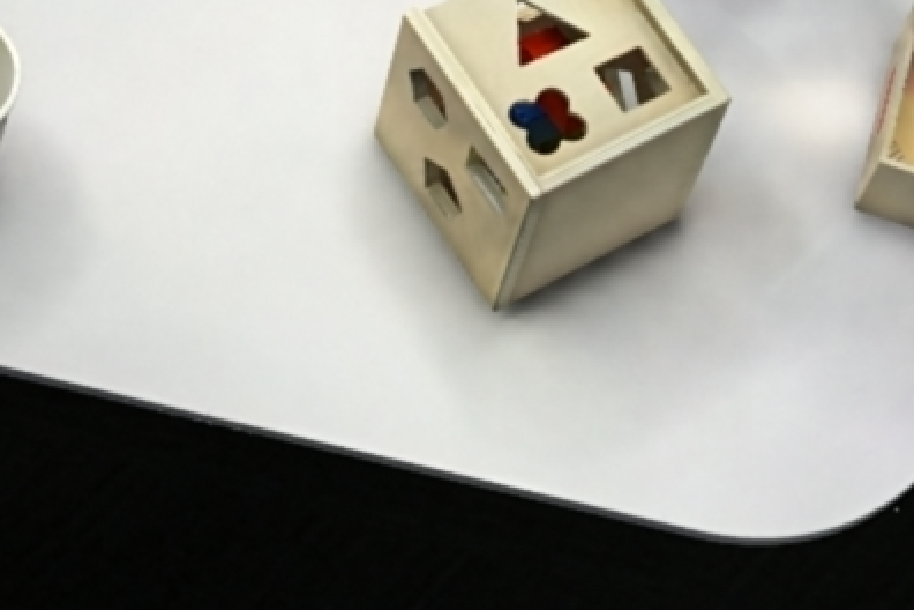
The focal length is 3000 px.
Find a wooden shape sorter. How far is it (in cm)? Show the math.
Position in the image: (649, 149)
Opposite edges: (418, 198), (675, 23)
Size in the image = √((675 - 418)² + (198 - 23)²) = 311 px
Real size ≈ 19.3 cm
Depth = focal length × real size / size in the image = 3000 × 19.3 / 311 = 186.2 cm
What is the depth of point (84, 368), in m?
1.697
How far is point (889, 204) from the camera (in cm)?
187.6
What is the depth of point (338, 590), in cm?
245.1
